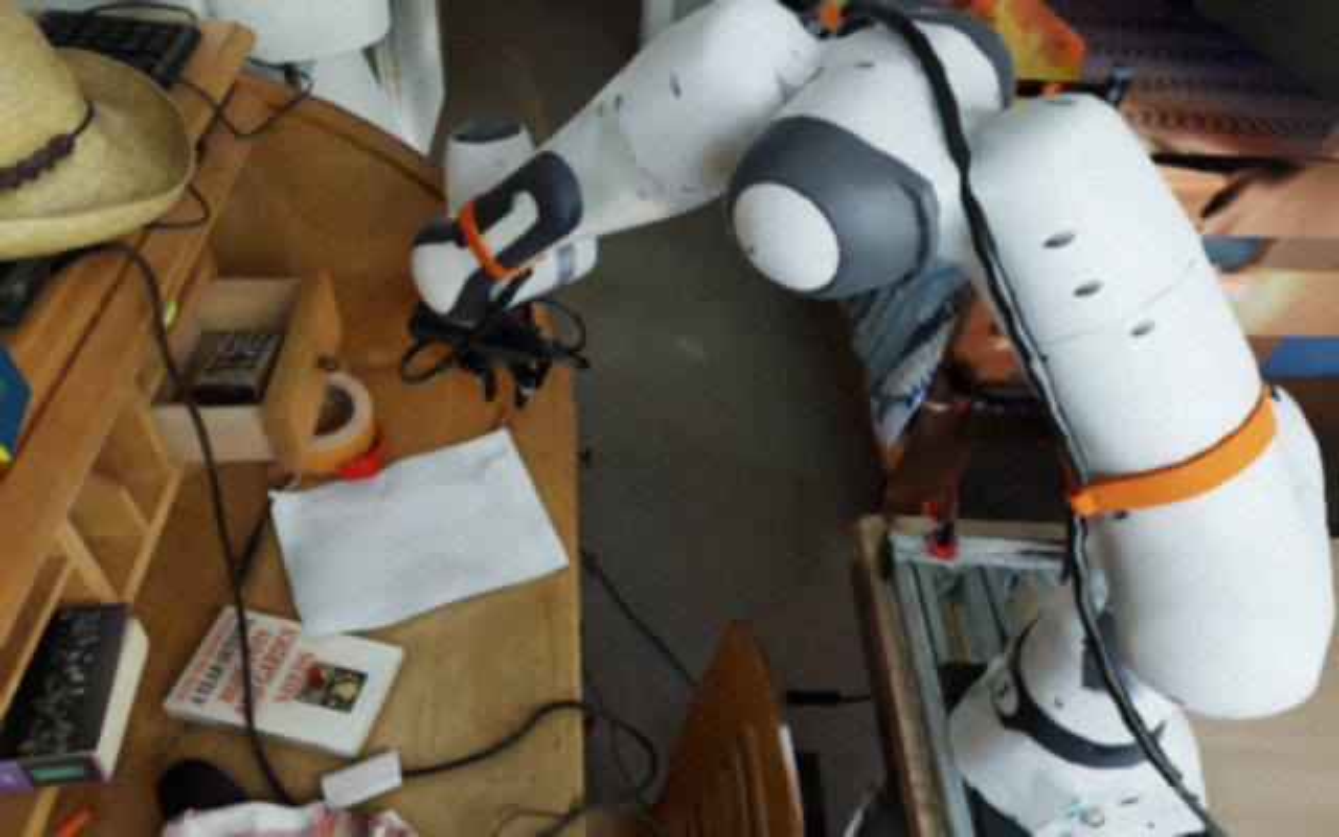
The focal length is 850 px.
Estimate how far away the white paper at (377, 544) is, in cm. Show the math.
Real size ~ 27.3 cm
Edge pixels: (286, 569), (539, 501)
Size in the image = sqrt((539 - 286)**2 + (569 - 501)**2) = 262 px
Distance from the camera = focal length * real size / size in the image = 850 * 27.3 / 262 = 88.6 cm
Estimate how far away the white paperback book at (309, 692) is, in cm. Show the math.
Real size ~ 10.5 cm
Edge pixels: (297, 744), (324, 634)
Size in the image = sqrt((324 - 297)**2 + (744 - 634)**2) = 113 px
Distance from the camera = focal length * real size / size in the image = 850 * 10.5 / 113 = 79.0 cm
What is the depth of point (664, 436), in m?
2.097
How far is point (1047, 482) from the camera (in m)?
2.095
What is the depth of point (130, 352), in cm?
58.3
